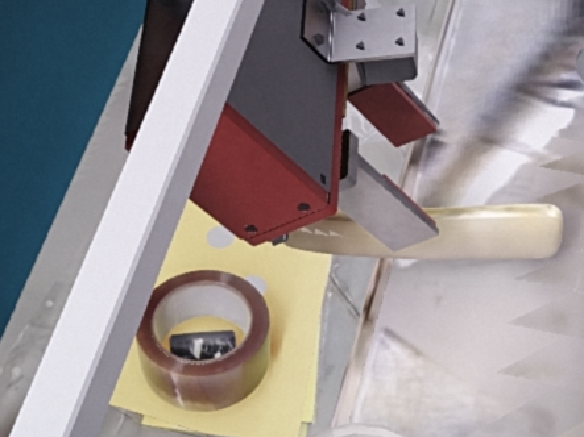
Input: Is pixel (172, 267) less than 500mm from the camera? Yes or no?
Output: no
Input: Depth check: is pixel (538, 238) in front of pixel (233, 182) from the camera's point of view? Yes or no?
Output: no
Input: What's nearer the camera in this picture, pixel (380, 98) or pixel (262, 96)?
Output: pixel (262, 96)
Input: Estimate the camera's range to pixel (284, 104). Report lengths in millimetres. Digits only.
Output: 520
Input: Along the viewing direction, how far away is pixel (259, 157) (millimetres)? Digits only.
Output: 502
